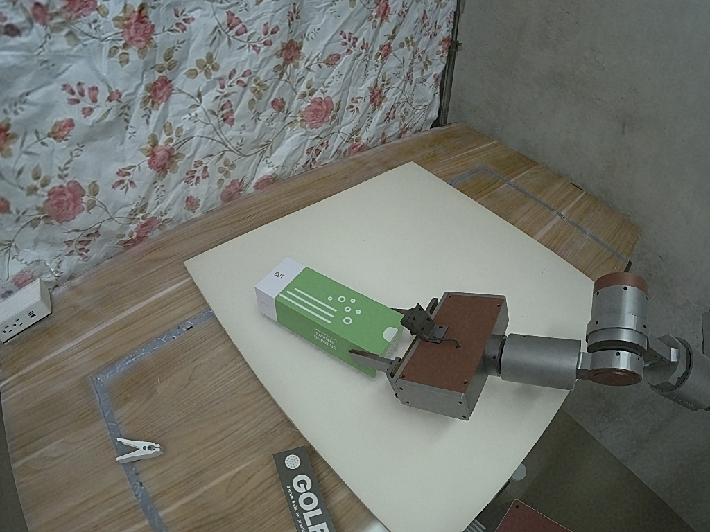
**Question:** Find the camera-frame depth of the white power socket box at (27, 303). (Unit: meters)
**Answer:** 0.477 metres

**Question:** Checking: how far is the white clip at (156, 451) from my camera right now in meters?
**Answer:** 0.378 metres

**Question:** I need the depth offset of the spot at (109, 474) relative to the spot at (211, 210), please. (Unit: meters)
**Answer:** -0.403 metres

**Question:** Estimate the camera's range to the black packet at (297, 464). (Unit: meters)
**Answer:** 0.371 metres

